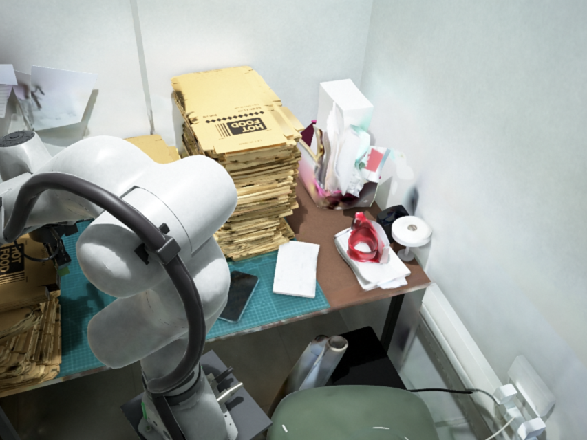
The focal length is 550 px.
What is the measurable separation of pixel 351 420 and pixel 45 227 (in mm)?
926

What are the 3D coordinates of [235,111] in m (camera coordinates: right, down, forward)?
(-0.146, -0.273, 1.375)

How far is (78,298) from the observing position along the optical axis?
141.4cm

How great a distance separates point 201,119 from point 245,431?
0.729m

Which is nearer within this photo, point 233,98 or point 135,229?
point 135,229

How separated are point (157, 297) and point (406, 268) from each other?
3.133ft

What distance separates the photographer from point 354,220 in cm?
158.9

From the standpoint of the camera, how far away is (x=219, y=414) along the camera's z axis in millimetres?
1124

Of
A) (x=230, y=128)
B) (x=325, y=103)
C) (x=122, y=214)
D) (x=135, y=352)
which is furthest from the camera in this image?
(x=325, y=103)

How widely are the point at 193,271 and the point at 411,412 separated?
1.028 m

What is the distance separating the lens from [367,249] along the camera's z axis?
1557 mm

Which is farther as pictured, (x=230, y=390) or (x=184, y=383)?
(x=230, y=390)

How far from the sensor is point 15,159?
957 millimetres

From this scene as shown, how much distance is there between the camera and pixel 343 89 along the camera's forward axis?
64.51 inches

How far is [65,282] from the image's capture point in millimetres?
1450

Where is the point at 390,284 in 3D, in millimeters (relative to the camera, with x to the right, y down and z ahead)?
(267, 177, 1502)

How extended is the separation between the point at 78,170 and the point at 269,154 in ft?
2.250

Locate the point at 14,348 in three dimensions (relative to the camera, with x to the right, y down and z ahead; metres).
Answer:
(-0.602, 0.277, 1.176)

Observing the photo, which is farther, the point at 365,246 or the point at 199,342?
the point at 365,246

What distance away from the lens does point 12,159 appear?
95.8cm

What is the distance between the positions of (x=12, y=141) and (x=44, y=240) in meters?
0.226

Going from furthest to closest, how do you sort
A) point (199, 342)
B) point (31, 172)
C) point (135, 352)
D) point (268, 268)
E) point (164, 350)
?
point (268, 268) → point (164, 350) → point (31, 172) → point (135, 352) → point (199, 342)

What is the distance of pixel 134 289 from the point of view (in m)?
0.645
